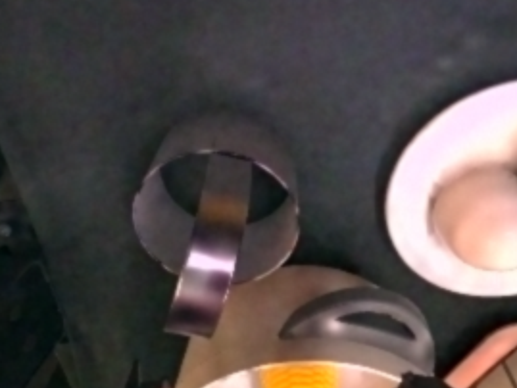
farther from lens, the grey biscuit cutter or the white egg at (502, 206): The white egg.
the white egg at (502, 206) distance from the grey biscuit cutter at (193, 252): 11.3 cm.
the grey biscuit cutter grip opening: 5.8 cm.
